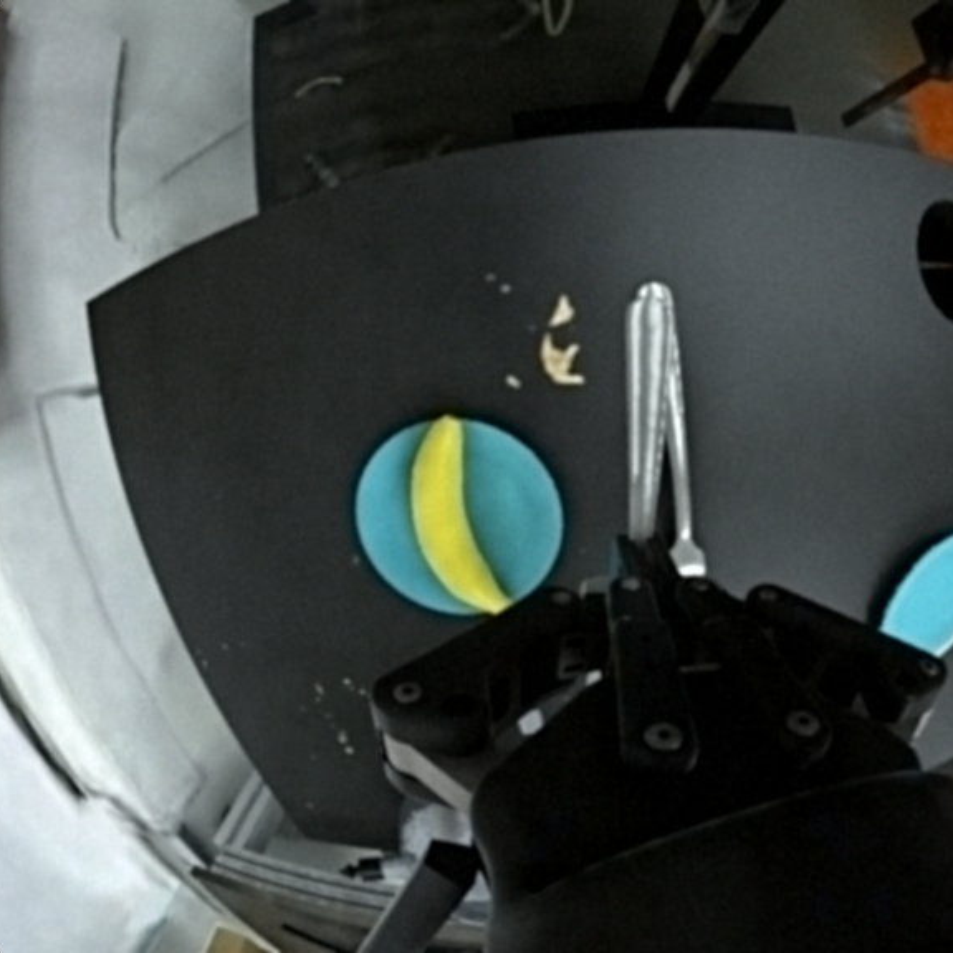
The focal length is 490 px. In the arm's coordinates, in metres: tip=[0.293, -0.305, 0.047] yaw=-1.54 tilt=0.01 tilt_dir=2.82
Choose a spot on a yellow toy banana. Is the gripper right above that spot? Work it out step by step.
Yellow toy banana: pixel (434, 455)
Where the gripper would land: (613, 498)
Offset right in the picture ≈ -0.078 m
Offset up in the picture ≈ 0.024 m
Picture right, in the arm's axes = (cos(yaw), sin(yaw)) = (cos(-1.54), sin(-1.54)) = (0.031, -1.000)
Picture up, in the arm's axes = (-sin(yaw), cos(yaw)) = (1.000, 0.031)
Move = offset right · picture right + offset up · picture up = -0.078 · (0.031, -1.000) + 0.024 · (1.000, 0.031) = (0.022, 0.079) m
New position = tip + move = (0.293, -0.305) + (0.022, 0.079) = (0.315, -0.226) m
Length of the move = √(0.022² + 0.079²) = 0.082 m
Lined up (within 0.02 m)? 0.082 ≥ 0.02, so no
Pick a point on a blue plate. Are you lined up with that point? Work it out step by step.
Blue plate: pixel (938, 617)
Where the gripper would land: (613, 498)
Offset right in the picture ≈ 0.238 m
Offset up in the picture ≈ -0.078 m
Picture right, in the arm's axes = (cos(yaw), sin(yaw)) = (cos(-1.54), sin(-1.54)) = (0.031, -1.000)
Picture up, in the arm's axes = (-sin(yaw), cos(yaw)) = (1.000, 0.031)
Move = offset right · picture right + offset up · picture up = 0.238 · (0.031, -1.000) + (-0.078) · (1.000, 0.031) = (-0.071, -0.240) m
New position = tip + move = (0.293, -0.305) + (-0.071, -0.240) = (0.222, -0.545) m
Length of the move = √((-0.071)² + (-0.240)²) = 0.250 m
Lined up (within 0.02 m)? 0.250 ≥ 0.02, so no
